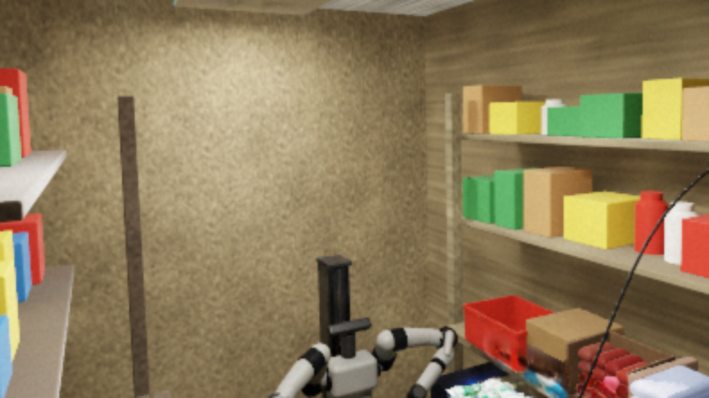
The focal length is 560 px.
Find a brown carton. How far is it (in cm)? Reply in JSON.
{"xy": [553, 334], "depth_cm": 185.4}
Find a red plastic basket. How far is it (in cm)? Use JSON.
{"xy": [489, 332], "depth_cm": 211.0}
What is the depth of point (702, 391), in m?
1.478
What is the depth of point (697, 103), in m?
1.519
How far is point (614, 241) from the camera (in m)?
1.898
